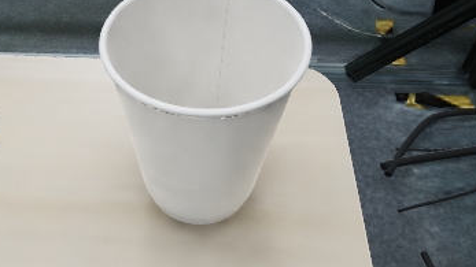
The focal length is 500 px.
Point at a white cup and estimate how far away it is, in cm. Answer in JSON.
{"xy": [179, 52], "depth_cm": 26.2}
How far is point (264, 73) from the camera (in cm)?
25.0
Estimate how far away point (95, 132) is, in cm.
32.0
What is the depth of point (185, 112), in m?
0.181
